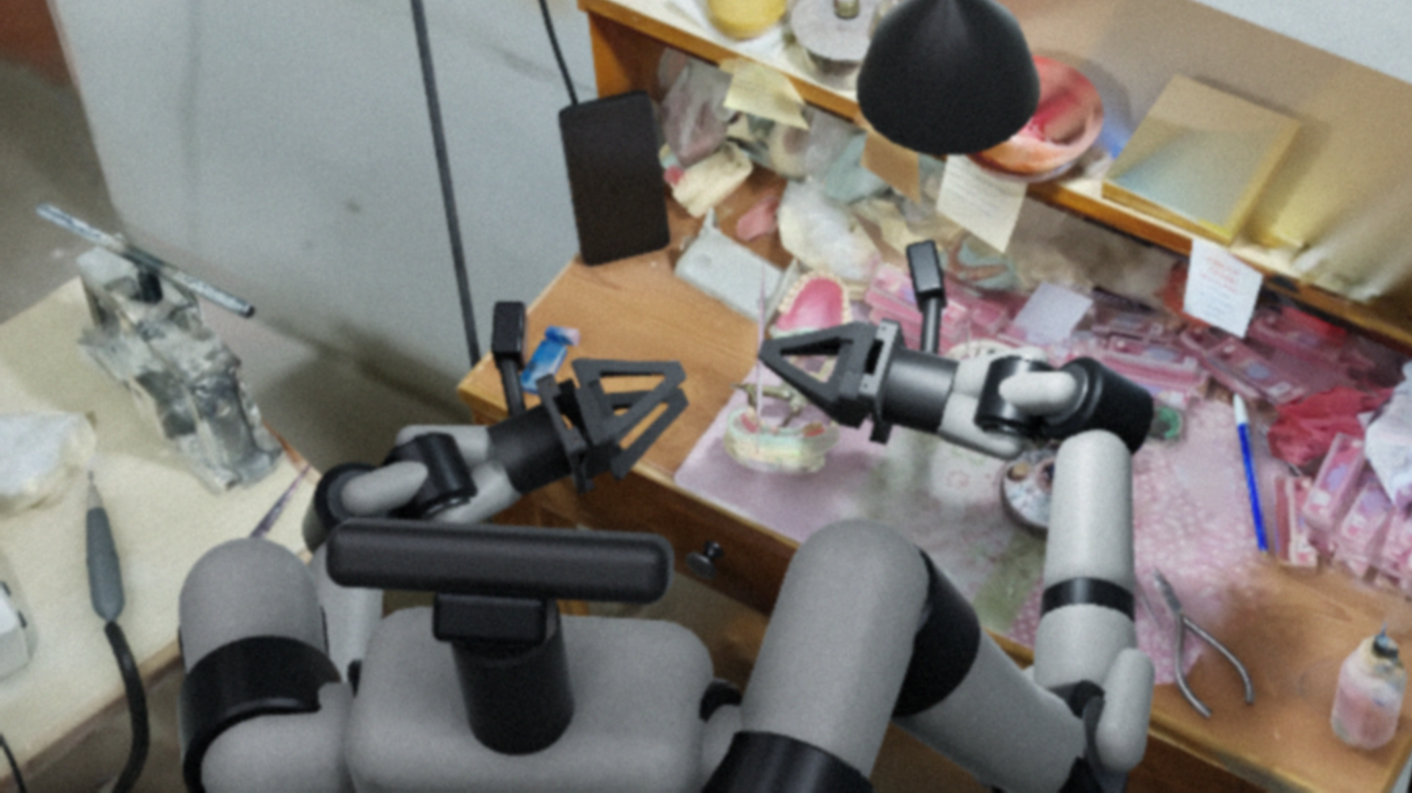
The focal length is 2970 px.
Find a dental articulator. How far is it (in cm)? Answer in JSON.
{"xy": [740, 416], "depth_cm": 228.8}
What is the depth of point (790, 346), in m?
2.17
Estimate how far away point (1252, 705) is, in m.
2.18
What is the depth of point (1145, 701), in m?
1.90
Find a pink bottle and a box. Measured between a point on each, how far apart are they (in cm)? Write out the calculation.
Pink bottle: pixel (1355, 709), depth ≈ 211.8 cm
Box: pixel (1201, 132), depth ≈ 215.2 cm
Offset in the image plane ≈ 42.8 cm
Depth offset = 215.2 − 211.8 = 3.4 cm
Distance = √(offset in the image plane² + depth offset²) = √(42.8² + 3.4²) = 42.9 cm
